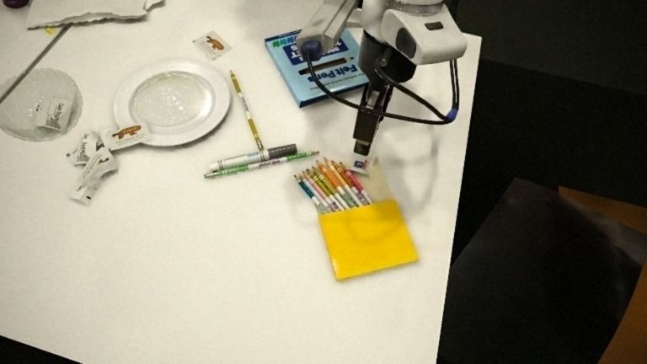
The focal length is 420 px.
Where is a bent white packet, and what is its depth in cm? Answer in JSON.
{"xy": [88, 173], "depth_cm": 62.1}
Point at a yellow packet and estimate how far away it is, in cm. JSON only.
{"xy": [368, 243], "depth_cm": 58.9}
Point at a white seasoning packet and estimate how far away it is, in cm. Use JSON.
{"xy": [126, 139], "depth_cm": 64.9}
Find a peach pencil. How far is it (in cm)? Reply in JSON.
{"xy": [333, 168], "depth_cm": 65.1}
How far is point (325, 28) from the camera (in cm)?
45.7
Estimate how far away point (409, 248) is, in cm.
58.9
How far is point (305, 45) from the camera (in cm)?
45.0
